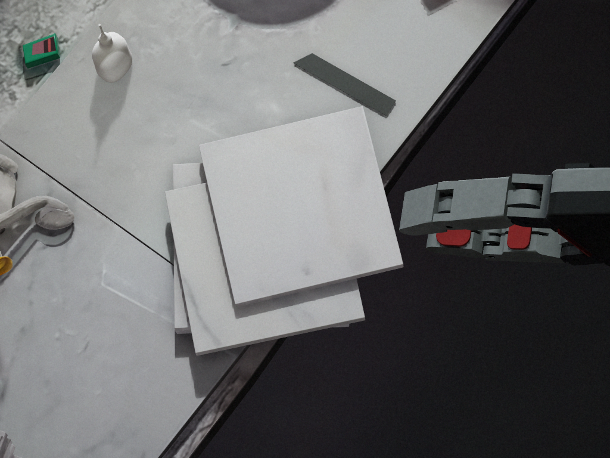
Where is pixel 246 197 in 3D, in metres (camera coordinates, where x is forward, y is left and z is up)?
(2.002, 0.051, 0.028)

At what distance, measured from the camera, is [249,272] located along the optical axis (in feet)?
6.495

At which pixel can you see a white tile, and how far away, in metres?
(303,188), 2.001 metres

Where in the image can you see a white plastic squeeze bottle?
[113,64]

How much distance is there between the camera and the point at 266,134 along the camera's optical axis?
2019 millimetres

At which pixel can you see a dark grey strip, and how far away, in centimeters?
[373, 102], 206.0 centimeters

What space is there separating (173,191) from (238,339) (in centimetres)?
15.0

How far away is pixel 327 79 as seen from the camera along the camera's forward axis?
2070 mm

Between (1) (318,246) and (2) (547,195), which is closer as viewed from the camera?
(2) (547,195)

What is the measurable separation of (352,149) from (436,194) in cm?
11.2

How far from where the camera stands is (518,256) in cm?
197.9

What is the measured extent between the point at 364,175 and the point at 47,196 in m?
0.284

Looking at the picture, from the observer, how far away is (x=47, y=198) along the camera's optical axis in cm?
203.2

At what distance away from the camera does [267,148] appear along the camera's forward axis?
79.33 inches

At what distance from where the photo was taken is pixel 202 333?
1975mm

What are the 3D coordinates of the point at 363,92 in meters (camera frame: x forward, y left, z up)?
(2.064, -0.053, 0.123)

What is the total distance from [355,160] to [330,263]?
0.097 m

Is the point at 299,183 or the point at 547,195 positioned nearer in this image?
the point at 547,195

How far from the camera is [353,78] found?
6.787 ft
